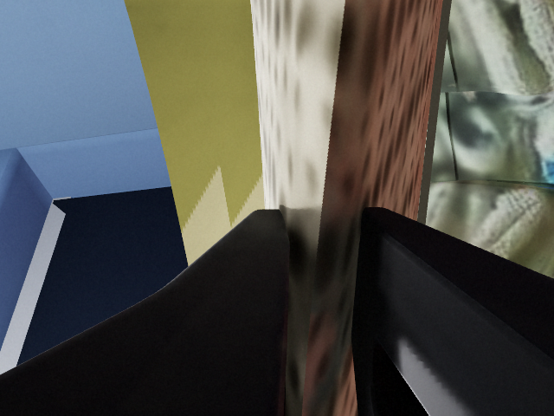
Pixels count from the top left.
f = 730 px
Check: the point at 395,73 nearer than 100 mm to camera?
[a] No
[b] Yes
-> b
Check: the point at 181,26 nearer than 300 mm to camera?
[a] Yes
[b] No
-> a
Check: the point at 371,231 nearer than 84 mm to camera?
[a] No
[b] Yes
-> b
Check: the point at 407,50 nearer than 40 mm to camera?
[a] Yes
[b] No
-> b
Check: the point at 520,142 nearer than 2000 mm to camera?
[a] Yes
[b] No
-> a
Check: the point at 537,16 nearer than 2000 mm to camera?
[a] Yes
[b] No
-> a
